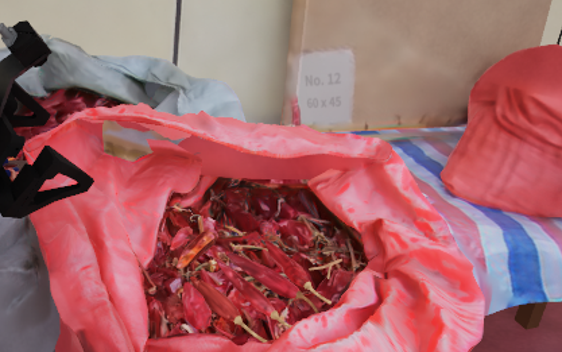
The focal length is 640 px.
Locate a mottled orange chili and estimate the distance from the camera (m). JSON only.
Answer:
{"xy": [194, 250], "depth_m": 0.769}

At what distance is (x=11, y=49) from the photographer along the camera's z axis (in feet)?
1.626

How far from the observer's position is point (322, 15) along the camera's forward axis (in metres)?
1.338

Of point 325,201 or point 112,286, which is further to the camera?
point 325,201

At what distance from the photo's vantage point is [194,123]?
30.64 inches

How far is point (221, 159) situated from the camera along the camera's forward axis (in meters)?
0.960

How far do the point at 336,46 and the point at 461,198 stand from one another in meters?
0.423

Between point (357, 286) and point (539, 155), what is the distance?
0.765 meters

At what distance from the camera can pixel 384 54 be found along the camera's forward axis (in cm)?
143.0

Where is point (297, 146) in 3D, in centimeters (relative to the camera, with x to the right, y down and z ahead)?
(2.0, -3.7, 80.3)

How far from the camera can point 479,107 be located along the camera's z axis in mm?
1437

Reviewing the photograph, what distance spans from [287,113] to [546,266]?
0.615 metres

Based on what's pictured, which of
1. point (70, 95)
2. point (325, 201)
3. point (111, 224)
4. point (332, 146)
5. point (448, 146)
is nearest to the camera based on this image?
point (111, 224)

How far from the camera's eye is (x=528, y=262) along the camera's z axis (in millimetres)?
1228

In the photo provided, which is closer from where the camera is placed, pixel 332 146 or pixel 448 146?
pixel 332 146

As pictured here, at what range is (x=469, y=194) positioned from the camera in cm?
137.3

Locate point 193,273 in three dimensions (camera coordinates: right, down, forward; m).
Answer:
(-0.106, 0.118, 0.769)

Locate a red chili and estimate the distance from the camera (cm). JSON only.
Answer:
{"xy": [250, 293], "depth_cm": 74.1}

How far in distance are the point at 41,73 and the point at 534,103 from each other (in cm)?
98.0
